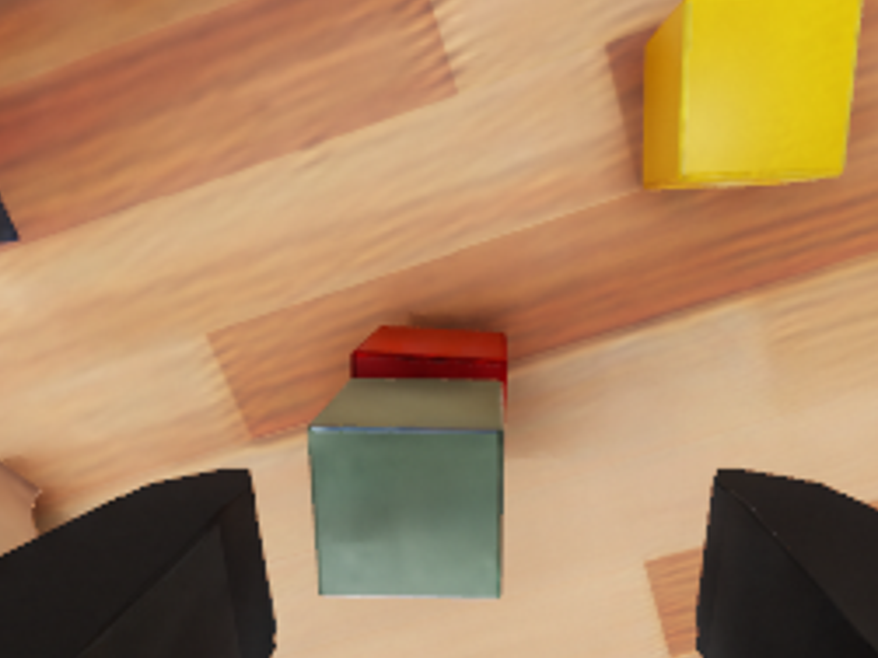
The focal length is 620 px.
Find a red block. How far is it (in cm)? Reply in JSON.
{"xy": [456, 358], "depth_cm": 11.8}
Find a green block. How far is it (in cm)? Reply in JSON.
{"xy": [432, 491], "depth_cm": 9.4}
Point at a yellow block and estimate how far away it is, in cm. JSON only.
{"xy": [711, 110], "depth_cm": 10.5}
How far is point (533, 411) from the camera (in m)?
0.15
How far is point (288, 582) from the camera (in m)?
0.17
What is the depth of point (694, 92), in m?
0.10
